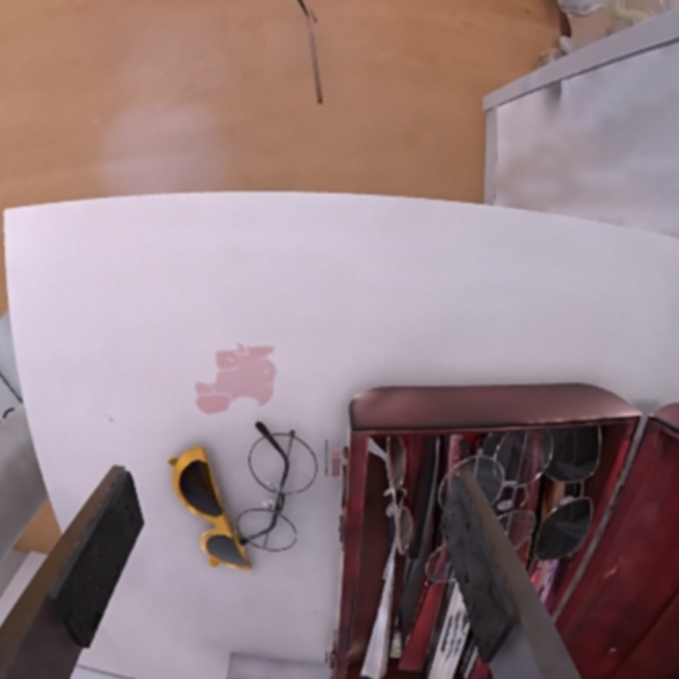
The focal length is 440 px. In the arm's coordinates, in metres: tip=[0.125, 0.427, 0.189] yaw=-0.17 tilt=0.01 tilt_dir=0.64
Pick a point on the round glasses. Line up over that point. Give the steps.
Round glasses: pixel (275, 452)
Where the gripper would land: (304, 324)
Offset right in the picture ≈ -0.023 m
Offset up in the picture ≈ -0.096 m
Picture right, in the arm's axes = (cos(yaw), sin(yaw)) = (cos(-0.17), sin(-0.17)) = (0.986, -0.169)
Picture up, in the arm's axes = (-sin(yaw), cos(yaw)) = (0.169, 0.986)
Move = offset right · picture right + offset up · picture up = -0.023 · (0.986, -0.169) + (-0.096) · (0.169, 0.986) = (-0.039, -0.091) m
Target = tip + move = (0.125, 0.427) + (-0.039, -0.091) = (0.086, 0.336) m
Distance to move = √((-0.039)² + (-0.091)²) = 0.099 m
Already lined up (within 0.02 m)? 0.099 ≥ 0.02, so no
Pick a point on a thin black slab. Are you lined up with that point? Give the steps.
Thin black slab: pixel (422, 534)
Where the gripper would land: (304, 324)
Offset right in the picture ≈ 0.094 m
Offset up in the picture ≈ -0.169 m
Picture right, in the arm's axes = (cos(yaw), sin(yaw)) = (cos(-0.17), sin(-0.17)) = (0.986, -0.169)
Picture up, in the arm's axes = (-sin(yaw), cos(yaw)) = (0.169, 0.986)
Move = offset right · picture right + offset up · picture up = 0.094 · (0.986, -0.169) + (-0.169) · (0.169, 0.986) = (0.064, -0.183) m
Target = tip + move = (0.125, 0.427) + (0.064, -0.183) = (0.189, 0.244) m
Distance to move = √(0.064² + (-0.183)²) = 0.194 m
Lined up (within 0.02 m)? 0.194 ≥ 0.02, so no
